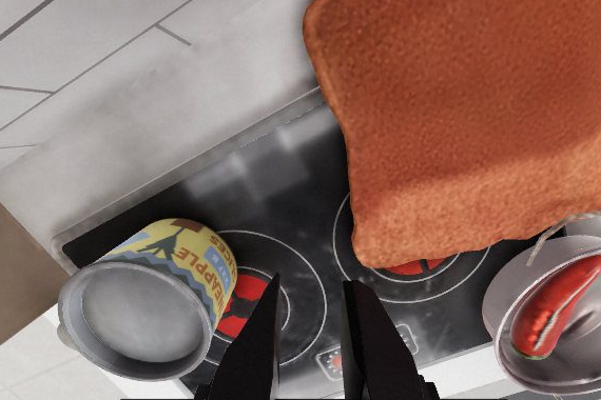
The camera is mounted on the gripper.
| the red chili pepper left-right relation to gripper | right |
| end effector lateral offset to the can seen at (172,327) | left by 6 cm |
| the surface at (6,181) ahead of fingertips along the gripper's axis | 8 cm |
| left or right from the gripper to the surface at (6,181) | left |
